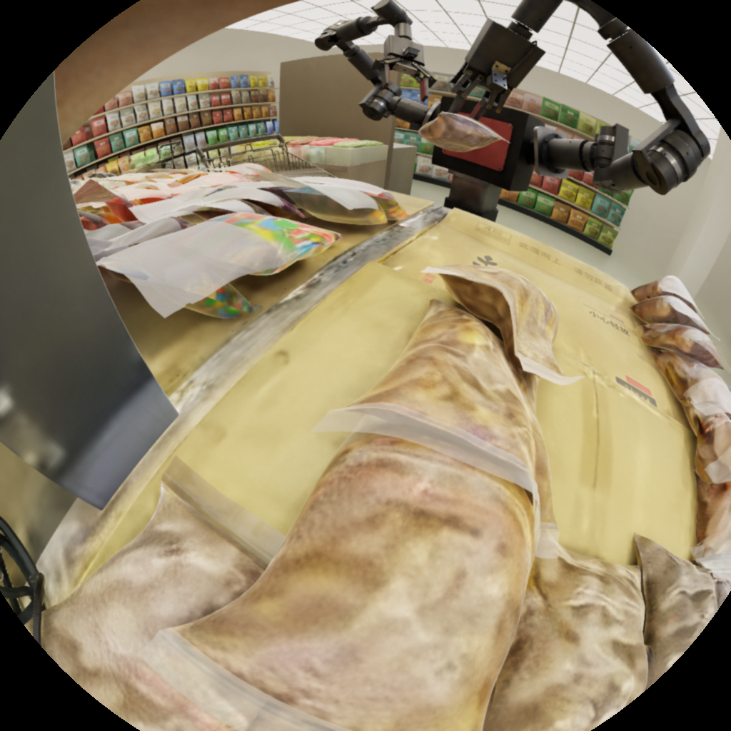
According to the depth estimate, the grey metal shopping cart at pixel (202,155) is 99.7 cm from the camera.
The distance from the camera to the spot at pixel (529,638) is 7.6 cm.
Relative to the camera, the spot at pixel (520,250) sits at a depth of 52.4 cm.
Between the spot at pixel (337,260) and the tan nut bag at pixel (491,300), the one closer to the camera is the tan nut bag at pixel (491,300).
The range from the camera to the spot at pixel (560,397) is 23.2 cm.
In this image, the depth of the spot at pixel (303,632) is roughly 6.6 cm.
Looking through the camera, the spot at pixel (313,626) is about 6.8 cm away.
